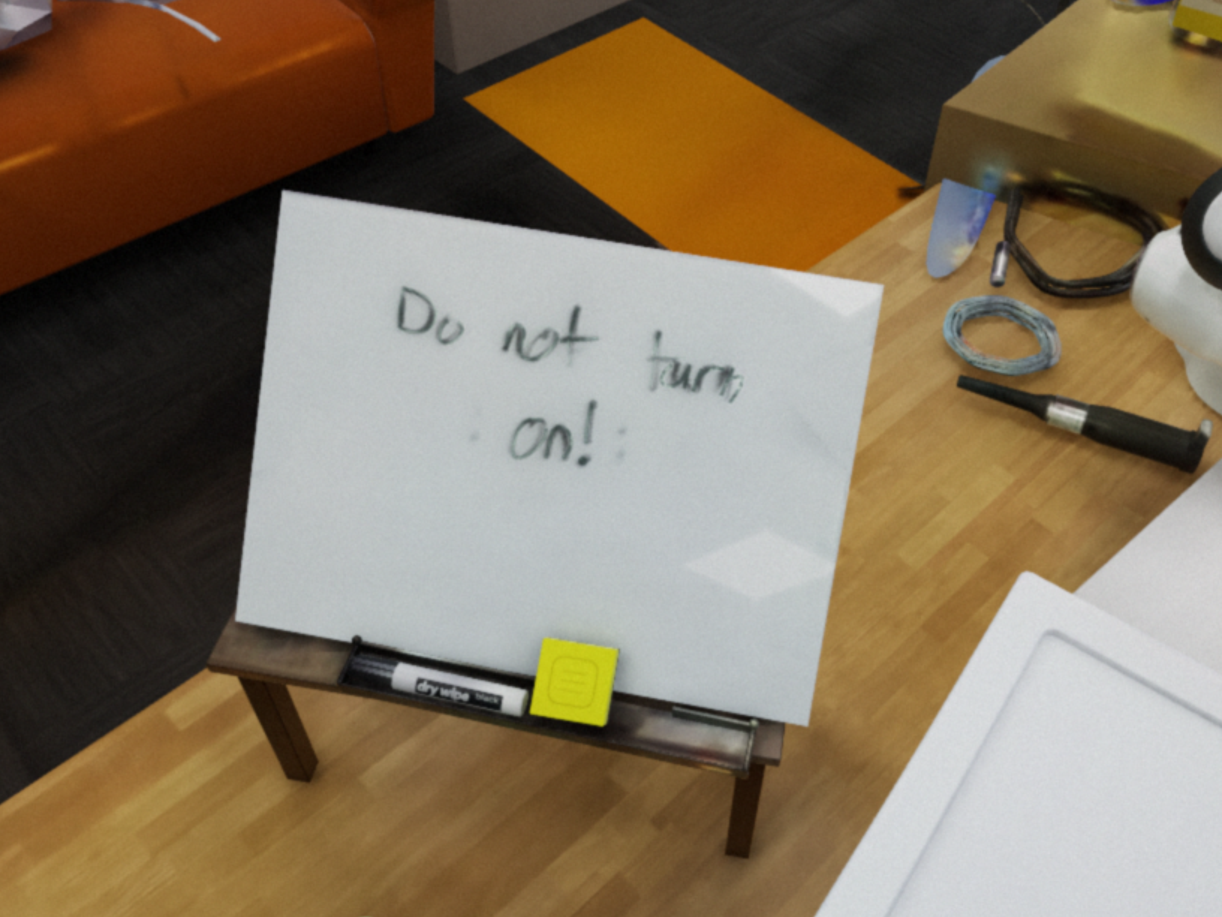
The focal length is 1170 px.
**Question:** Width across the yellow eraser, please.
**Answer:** 52mm

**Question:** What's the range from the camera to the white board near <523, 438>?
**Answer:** 778mm

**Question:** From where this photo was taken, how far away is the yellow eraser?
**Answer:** 765mm

